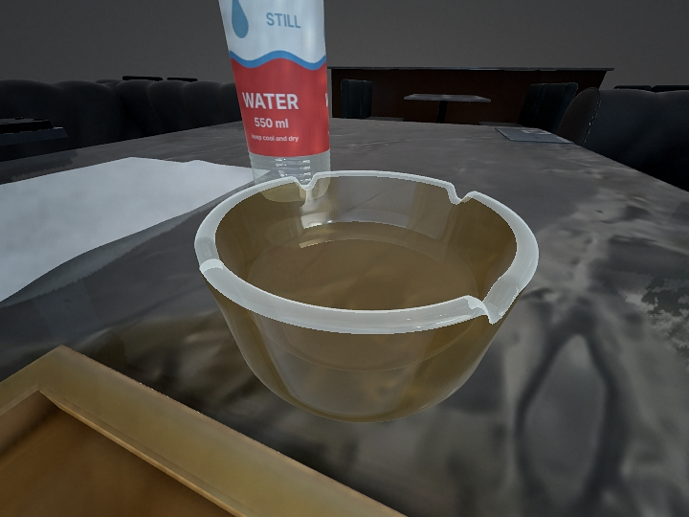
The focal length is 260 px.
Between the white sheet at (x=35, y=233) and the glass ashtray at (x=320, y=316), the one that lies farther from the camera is the white sheet.
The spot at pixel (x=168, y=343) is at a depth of 9.6 centimetres.
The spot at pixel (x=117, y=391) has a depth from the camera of 6.1 centimetres.
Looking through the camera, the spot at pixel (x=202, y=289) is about 12.0 centimetres away.
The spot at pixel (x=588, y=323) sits 10.3 centimetres from the camera.
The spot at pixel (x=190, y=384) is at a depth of 8.3 centimetres.
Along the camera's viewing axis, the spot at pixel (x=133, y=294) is 11.8 centimetres out.
